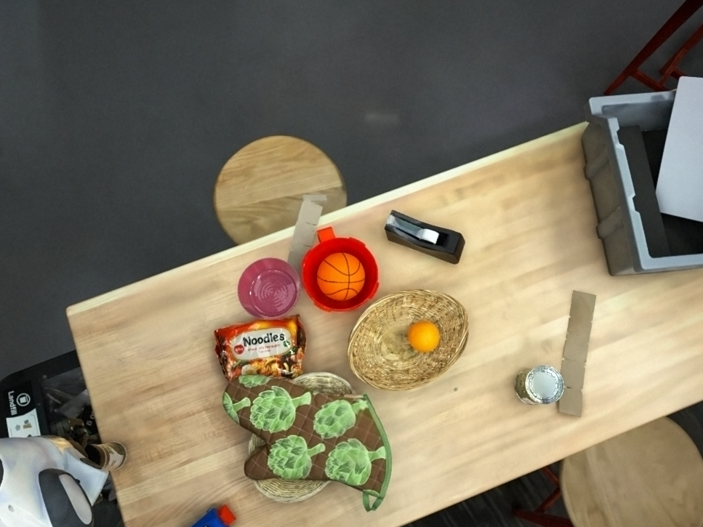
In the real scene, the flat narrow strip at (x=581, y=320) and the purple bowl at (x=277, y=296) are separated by 0.587 meters, point to point.
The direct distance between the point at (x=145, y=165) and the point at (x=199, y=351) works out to 1.372 meters.
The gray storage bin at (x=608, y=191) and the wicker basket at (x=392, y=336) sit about 0.495 meters from each other.
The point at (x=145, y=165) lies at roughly 2.311 meters from the camera.
